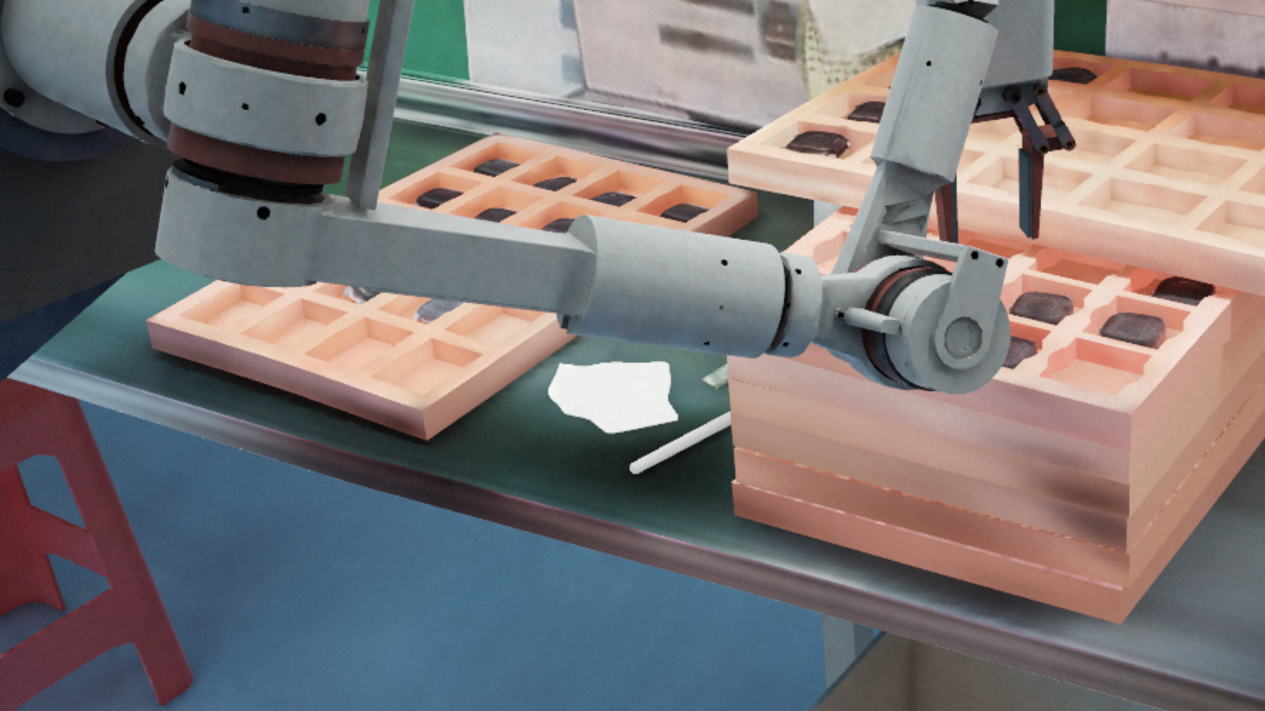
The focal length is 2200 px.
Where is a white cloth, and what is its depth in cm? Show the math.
Location: (623, 391)
Endpoints: (549, 397), (668, 397)
Size in pixels = 668 - 549 = 119 px
Actual size ≈ 10.3 cm
Distance from the camera = focal length · actual size / size in pixels = 2200 · 10.3 / 119 = 190.4 cm
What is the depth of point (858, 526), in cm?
164.1
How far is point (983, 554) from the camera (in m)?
1.589
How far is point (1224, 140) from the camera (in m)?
1.784
